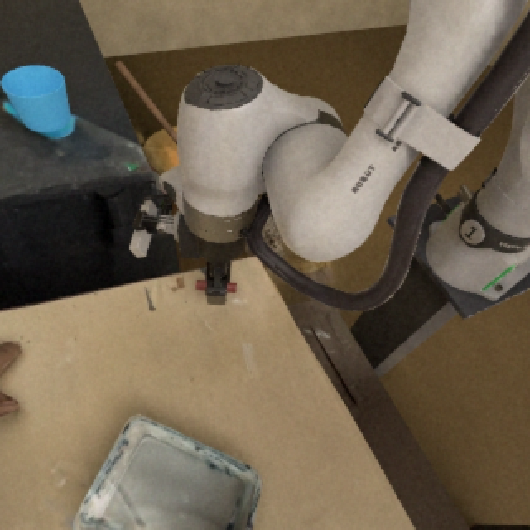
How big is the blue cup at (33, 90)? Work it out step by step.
Physical size ≈ 14.8 cm
Edges: (29, 66), (41, 132)
Size in pixels = sqrt((41 - 29)^2 + (132 - 66)^2) = 67 px
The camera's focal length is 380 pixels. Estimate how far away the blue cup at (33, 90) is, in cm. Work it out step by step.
Distance from the camera = focal length * physical size / size in pixels = 380 * 14.8 / 67 = 83.9 cm
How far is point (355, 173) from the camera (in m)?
0.295
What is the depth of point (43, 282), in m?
1.030
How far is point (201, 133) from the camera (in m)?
0.329
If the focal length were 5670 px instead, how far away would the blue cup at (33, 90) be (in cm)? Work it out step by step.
Distance from the camera = focal length * physical size / size in pixels = 5670 * 14.8 / 67 = 1252.5 cm
